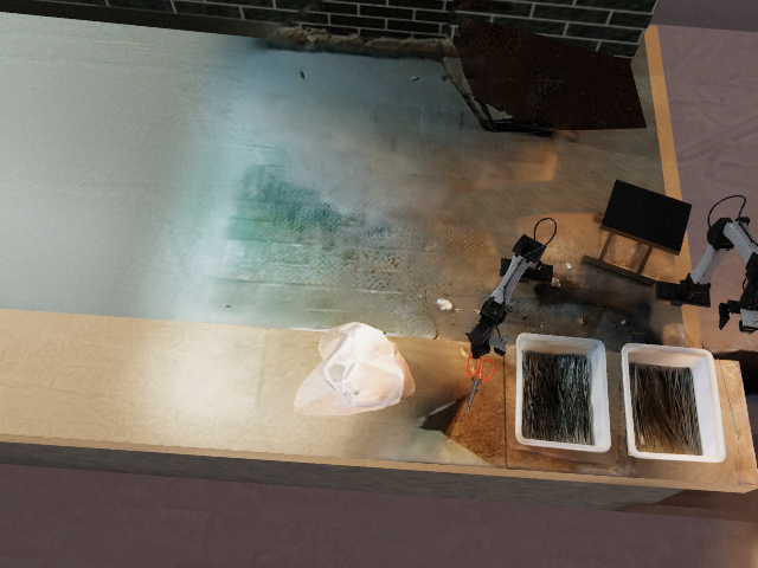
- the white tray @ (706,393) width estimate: 0.3 m
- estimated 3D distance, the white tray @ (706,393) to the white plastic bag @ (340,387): 1.3 m
